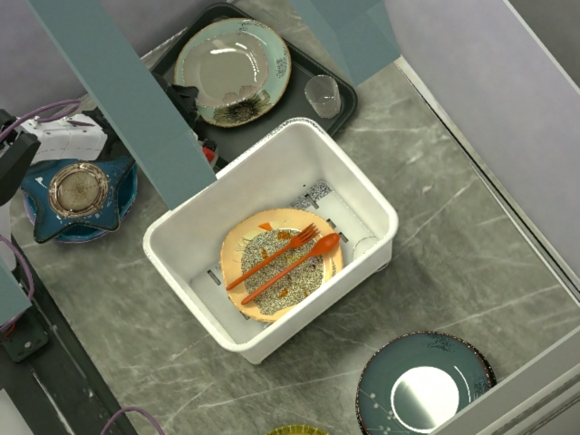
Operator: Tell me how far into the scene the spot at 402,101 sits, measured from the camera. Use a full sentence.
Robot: The spot at 402,101 has a depth from the camera of 12.6 ft.
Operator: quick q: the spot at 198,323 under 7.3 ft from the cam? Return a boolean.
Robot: False
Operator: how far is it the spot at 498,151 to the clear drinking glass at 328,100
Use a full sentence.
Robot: The vector from the spot at 498,151 to the clear drinking glass at 328,100 has a length of 1.3 ft.
